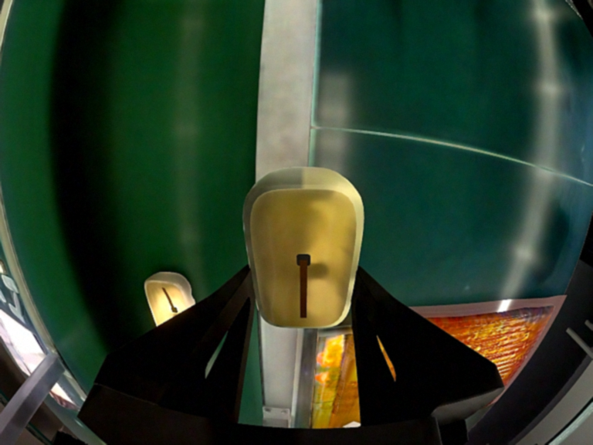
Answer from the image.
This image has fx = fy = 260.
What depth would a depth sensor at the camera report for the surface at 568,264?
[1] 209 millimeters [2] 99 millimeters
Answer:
1
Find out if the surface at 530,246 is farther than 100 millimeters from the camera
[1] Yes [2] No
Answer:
1
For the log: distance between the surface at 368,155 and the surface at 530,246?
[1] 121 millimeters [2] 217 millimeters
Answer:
2
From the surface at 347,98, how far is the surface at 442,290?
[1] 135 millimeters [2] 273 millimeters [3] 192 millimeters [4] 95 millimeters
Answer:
3
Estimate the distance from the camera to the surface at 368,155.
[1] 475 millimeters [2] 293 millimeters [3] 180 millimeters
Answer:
3
